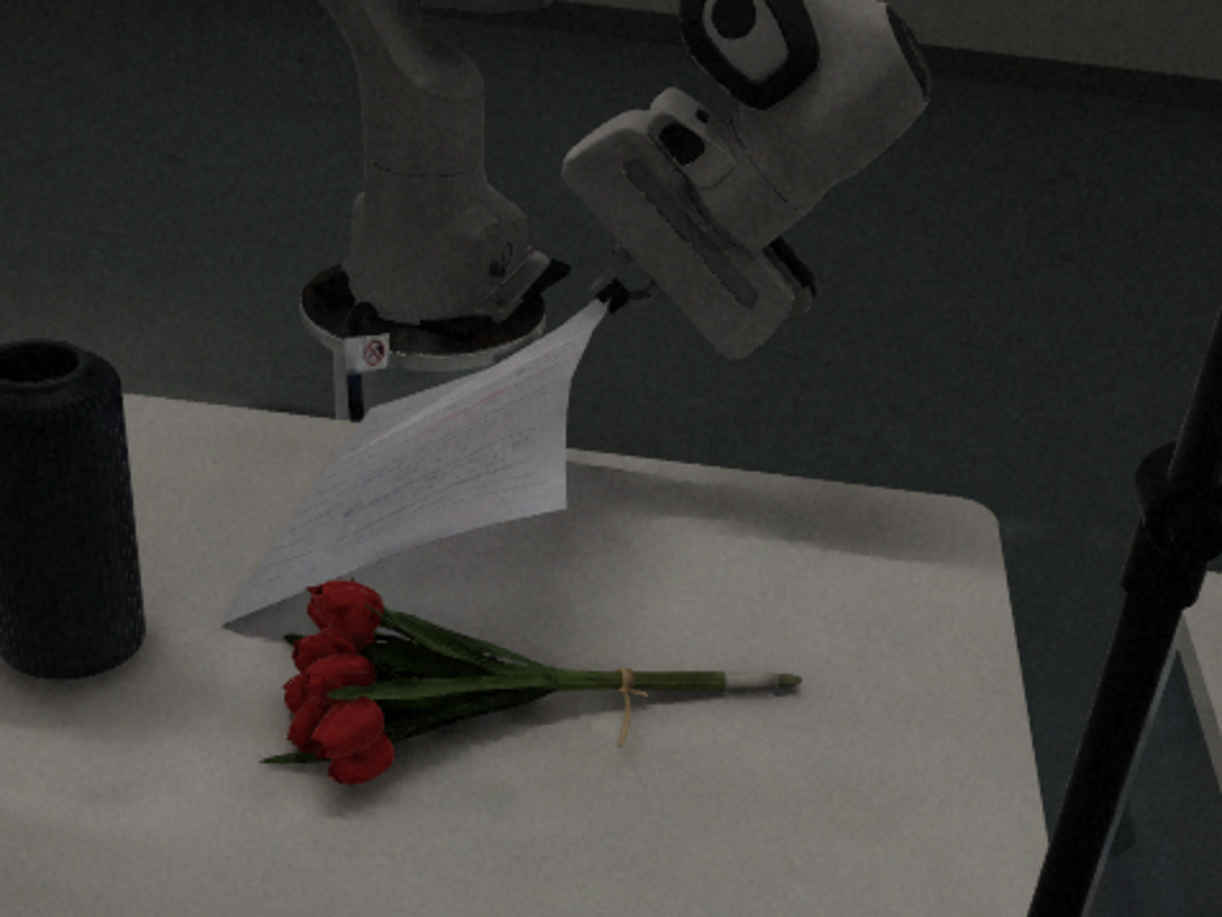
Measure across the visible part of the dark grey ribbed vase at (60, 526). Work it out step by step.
True span ≈ 21.7 cm
Edges: (26, 338), (87, 675)
Span in pixels = √((87 − 26)² + (675 − 338)²) = 342 px
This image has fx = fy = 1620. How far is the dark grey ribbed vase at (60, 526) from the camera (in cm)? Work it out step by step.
Depth = focal length × true span / span in pixels = 1620 × 21.7 / 342 = 102.8 cm
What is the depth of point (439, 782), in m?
1.010
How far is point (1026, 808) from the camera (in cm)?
104.4
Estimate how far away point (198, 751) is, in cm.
101.2
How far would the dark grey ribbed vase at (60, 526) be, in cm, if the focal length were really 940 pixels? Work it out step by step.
Depth = focal length × true span / span in pixels = 940 × 21.7 / 342 = 59.6 cm
